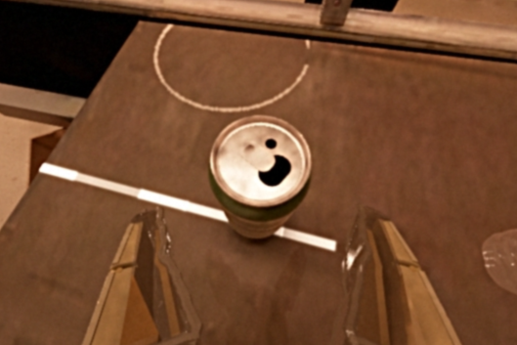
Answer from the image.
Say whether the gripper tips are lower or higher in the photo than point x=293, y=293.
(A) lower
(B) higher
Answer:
(B)
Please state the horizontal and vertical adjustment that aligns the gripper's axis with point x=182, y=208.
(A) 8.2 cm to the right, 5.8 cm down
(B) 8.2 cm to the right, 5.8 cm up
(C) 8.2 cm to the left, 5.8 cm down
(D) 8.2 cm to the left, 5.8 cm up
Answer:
(C)
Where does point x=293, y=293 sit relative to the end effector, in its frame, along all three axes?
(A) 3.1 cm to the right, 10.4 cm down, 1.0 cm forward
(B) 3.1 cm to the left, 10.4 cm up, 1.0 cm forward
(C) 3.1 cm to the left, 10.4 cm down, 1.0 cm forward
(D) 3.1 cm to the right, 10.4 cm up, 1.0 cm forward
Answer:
(A)
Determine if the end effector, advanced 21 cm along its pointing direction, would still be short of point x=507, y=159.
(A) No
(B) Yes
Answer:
(A)
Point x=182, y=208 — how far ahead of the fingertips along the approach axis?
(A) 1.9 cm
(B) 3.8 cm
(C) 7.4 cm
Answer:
(C)
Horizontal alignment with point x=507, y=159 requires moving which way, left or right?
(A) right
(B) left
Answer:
(A)
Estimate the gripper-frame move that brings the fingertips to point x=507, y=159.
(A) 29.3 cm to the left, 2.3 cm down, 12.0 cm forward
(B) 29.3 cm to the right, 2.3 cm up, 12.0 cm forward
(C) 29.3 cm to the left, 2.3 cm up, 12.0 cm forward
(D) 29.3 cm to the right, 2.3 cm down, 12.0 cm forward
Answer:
(D)
